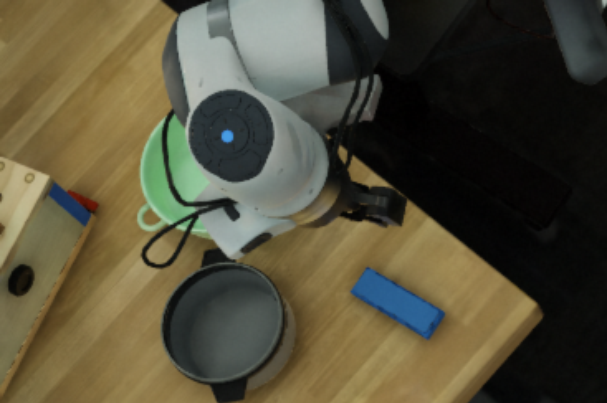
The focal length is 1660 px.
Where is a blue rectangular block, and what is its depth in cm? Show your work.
Location: (396, 296)
Endpoints: (359, 279), (437, 326)
Apparent span = √((437 - 359)² + (326 - 279)²) = 91 px
Real span ≈ 9.6 cm
Depth = focal length · real span / apparent span = 1660 · 9.6 / 91 = 175.1 cm
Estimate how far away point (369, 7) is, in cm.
132.7
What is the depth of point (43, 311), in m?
1.75
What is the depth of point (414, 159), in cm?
256.7
